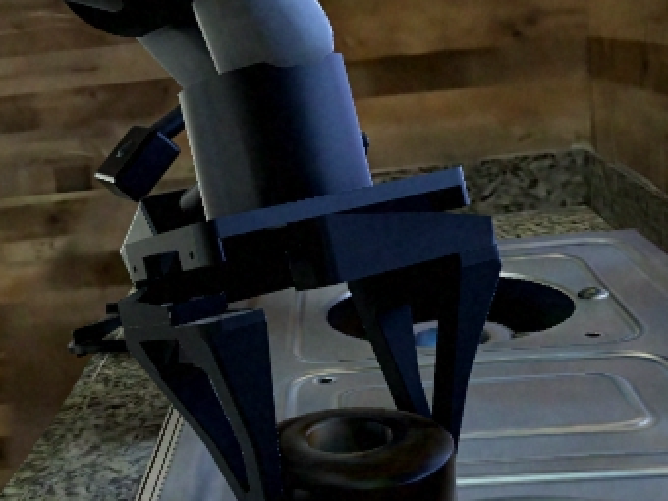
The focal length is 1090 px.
The segment joining the dark burner cap at (405, 460) and pixel (46, 391) has a length of 1325 mm.
The segment joining pixel (20, 435) and pixel (272, 79) has a length of 1380 mm.
The segment joining pixel (183, 333) and pixel (171, 28) has a length of 107 mm.
The segment joining pixel (268, 376) and pixel (55, 36) has a length of 1246 mm.
Between pixel (46, 391) and pixel (268, 376), the lens is nearest to pixel (268, 376).
